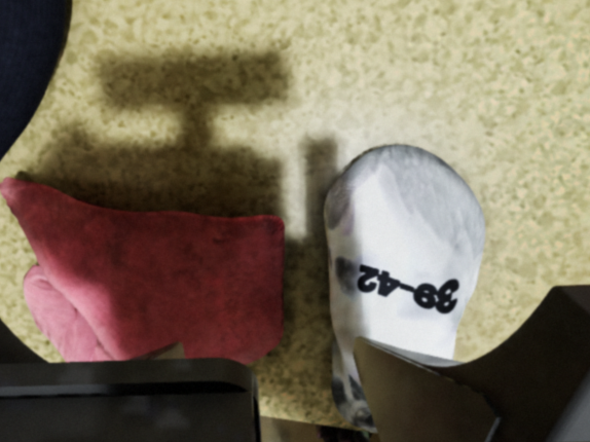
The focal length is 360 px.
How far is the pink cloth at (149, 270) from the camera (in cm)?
19.8
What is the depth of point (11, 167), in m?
0.217
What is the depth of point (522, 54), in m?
0.185
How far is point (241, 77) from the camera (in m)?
0.198
